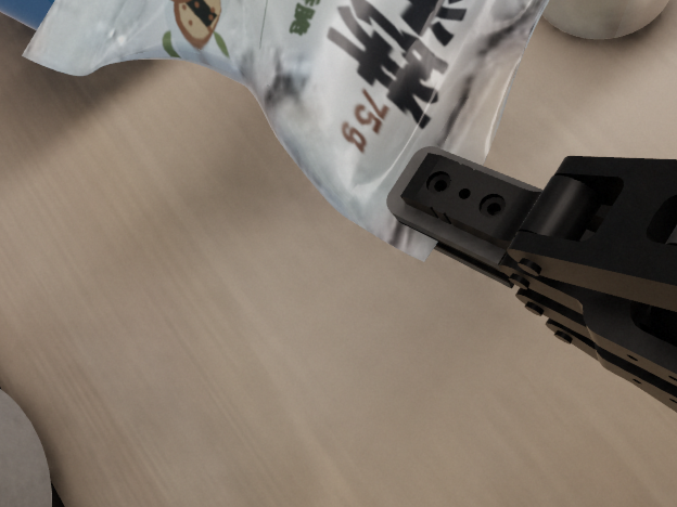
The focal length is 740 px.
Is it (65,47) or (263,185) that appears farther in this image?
(263,185)

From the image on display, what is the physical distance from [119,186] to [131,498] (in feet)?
0.544

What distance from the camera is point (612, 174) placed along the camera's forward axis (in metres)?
0.150

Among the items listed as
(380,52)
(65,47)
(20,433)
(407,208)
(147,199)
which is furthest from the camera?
(147,199)

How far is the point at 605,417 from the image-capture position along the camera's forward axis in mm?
340

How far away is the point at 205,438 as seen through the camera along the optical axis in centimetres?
36.2

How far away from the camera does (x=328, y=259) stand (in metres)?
0.377

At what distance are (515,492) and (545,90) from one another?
197 millimetres

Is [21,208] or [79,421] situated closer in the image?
[79,421]

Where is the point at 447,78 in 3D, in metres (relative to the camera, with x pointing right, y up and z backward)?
(0.032, 0.052, -0.225)

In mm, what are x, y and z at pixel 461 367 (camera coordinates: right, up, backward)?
(58, -54, -354)

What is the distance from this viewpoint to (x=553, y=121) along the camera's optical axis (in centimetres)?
38.0

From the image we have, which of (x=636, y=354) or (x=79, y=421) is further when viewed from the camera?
(x=79, y=421)

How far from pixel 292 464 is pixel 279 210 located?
12.8cm

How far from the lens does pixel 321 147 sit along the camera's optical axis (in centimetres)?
22.4

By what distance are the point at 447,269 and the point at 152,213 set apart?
0.524 feet

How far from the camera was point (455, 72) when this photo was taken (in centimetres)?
22.5

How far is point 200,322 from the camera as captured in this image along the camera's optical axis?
378 mm

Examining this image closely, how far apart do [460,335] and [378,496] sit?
84 millimetres

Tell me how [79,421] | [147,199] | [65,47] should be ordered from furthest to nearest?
[147,199]
[79,421]
[65,47]

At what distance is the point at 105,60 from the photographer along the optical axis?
26.8 cm

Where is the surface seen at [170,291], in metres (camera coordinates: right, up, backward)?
(-0.088, -0.020, -0.385)

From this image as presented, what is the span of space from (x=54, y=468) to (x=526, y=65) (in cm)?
31.8
